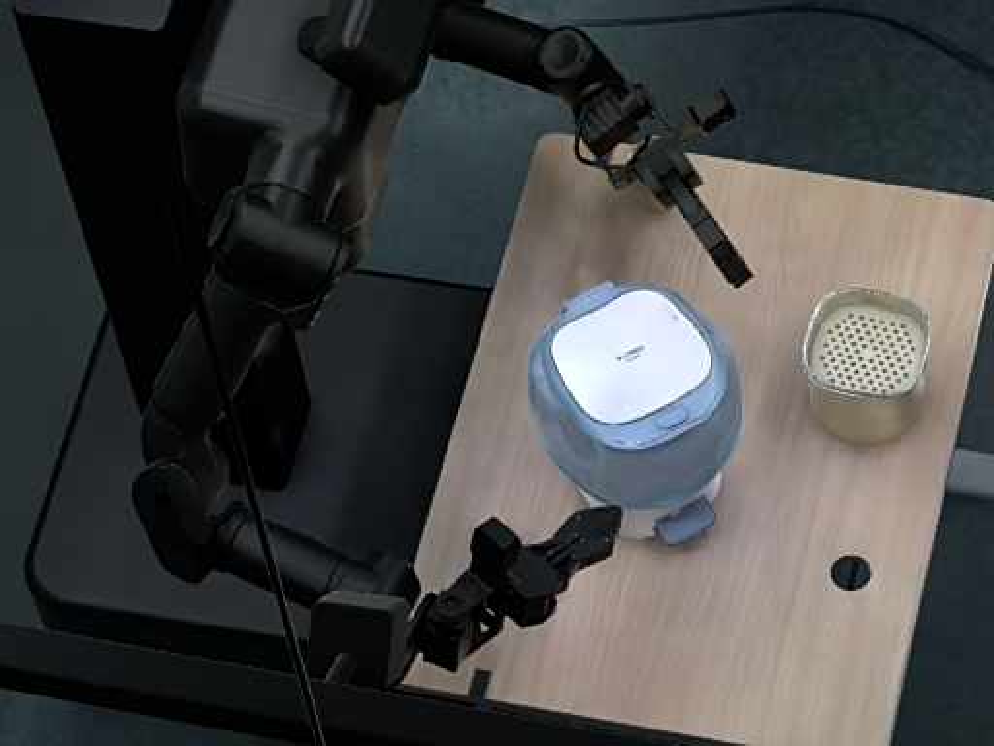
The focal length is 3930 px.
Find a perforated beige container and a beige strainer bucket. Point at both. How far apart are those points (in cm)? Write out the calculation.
Perforated beige container: at (870, 311), depth ≈ 469.8 cm
Beige strainer bucket: at (878, 430), depth ≈ 468.3 cm
Gap in the image plane ≈ 14.1 cm
Depth gap = 469.8 - 468.3 = 1.5 cm
Distance = √(gap in the image plane² + depth gap²) = √(14.1² + 1.5²) = 14.2 cm
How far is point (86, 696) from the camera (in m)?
3.001
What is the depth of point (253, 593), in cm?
508.9
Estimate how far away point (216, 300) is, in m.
4.306
